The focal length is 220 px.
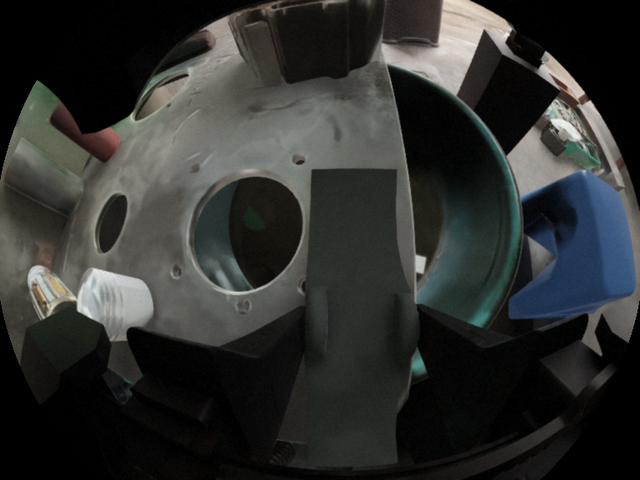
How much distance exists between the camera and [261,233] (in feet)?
1.20

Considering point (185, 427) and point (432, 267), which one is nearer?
point (185, 427)

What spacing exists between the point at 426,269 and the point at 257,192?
317 mm

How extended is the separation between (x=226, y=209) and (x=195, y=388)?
1.232 ft

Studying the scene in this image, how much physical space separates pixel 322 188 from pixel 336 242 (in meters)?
0.03

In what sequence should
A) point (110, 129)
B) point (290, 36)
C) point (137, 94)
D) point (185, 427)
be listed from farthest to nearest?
1. point (110, 129)
2. point (290, 36)
3. point (185, 427)
4. point (137, 94)

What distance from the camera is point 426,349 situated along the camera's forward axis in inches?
3.14

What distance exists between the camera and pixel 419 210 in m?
0.35

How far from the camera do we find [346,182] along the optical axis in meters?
0.13

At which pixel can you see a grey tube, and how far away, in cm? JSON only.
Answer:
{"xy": [71, 200], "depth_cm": 14.6}

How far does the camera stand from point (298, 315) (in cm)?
9.0

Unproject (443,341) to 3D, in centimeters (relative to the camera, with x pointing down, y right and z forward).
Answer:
(3.7, 4.5, 6.8)

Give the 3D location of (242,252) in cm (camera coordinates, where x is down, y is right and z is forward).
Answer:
(2.0, -13.0, 36.0)

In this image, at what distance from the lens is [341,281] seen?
0.362ft

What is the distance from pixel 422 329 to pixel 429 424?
280 millimetres

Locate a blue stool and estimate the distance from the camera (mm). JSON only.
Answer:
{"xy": [563, 222], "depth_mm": 254}

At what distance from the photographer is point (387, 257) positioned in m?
0.11

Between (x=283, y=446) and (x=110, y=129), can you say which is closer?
(x=110, y=129)

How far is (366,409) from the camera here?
0.301 ft
